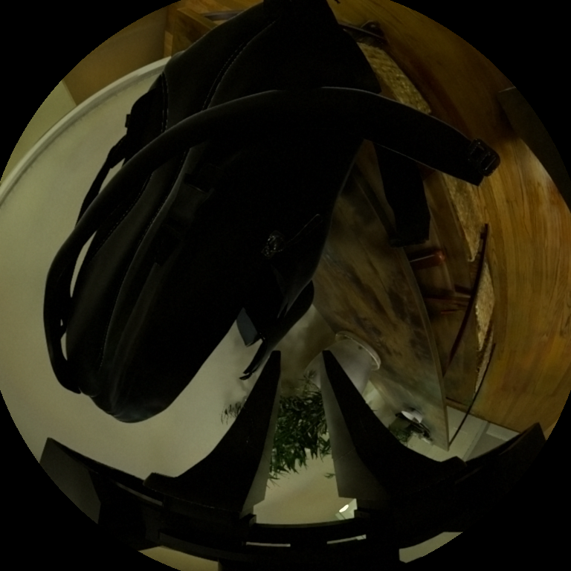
Tell me by how much the green plant at x=290, y=436 is farther from the camera than the black bag at x=274, y=172.
About 371 millimetres.
Tell me by how much the spot at x=278, y=513 is farther from the camera than the spot at x=234, y=74.
About 532 millimetres.
Tell me by how much the white pot saucer at x=375, y=355 is farther from the camera than the spot at x=189, y=123.
About 382 millimetres.
Tell me by how much the spot at x=516, y=294 is farther from the camera than the spot at x=221, y=75.
About 483 millimetres.
